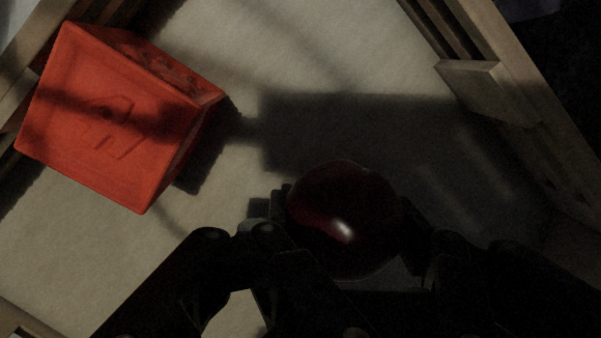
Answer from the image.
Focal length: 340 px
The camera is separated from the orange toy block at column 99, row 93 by 123 mm.
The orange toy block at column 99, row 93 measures 72 mm across.
